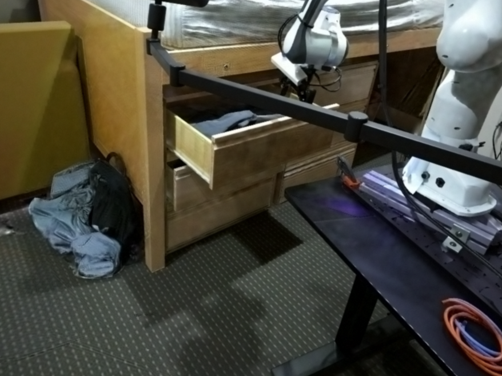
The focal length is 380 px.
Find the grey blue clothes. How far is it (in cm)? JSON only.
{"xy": [66, 212], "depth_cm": 176.1}
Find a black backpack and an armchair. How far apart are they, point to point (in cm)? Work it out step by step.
Black backpack: pixel (111, 187), depth ≈ 163.5 cm
Armchair: pixel (17, 102), depth ≈ 165.5 cm
Offset across the image ≈ 55.7 cm
Depth offset = 165.5 - 163.5 = 2.0 cm
Distance = sqrt(offset across the image^2 + depth offset^2) = sqrt(55.7^2 + 2.0^2) = 55.7 cm
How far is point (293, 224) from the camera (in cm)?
200.8
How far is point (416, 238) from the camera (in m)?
0.828
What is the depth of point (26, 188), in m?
1.844
